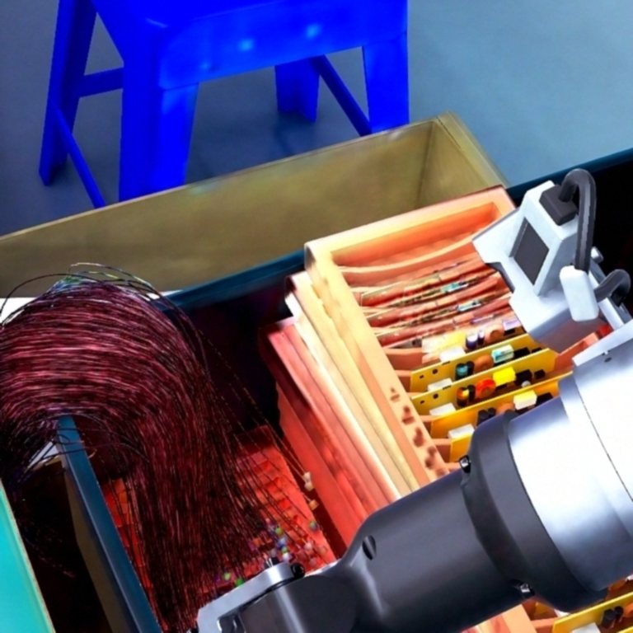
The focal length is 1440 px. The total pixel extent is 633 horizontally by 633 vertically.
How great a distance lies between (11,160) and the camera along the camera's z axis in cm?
192.5

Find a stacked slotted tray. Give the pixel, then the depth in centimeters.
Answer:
(337,368), 95.9 centimeters

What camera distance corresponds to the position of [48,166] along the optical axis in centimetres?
186.6

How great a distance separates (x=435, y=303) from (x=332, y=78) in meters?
0.951

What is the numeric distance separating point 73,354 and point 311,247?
0.584 feet

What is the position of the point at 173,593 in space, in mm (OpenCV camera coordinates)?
(-97, 188, 981)

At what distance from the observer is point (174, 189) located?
1.389 meters

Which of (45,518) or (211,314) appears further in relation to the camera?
(45,518)

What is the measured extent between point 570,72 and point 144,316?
132.1cm

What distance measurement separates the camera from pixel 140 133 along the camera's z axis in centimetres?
151.2

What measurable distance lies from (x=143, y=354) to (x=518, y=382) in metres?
0.245

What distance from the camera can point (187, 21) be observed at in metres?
1.431

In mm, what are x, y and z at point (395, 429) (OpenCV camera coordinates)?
(50, 71, 910)

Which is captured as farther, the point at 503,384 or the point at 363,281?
the point at 363,281

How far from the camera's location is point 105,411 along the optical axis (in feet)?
3.053

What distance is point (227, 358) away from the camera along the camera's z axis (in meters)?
1.059

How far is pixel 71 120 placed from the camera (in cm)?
187.2

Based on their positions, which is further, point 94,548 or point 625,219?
point 625,219
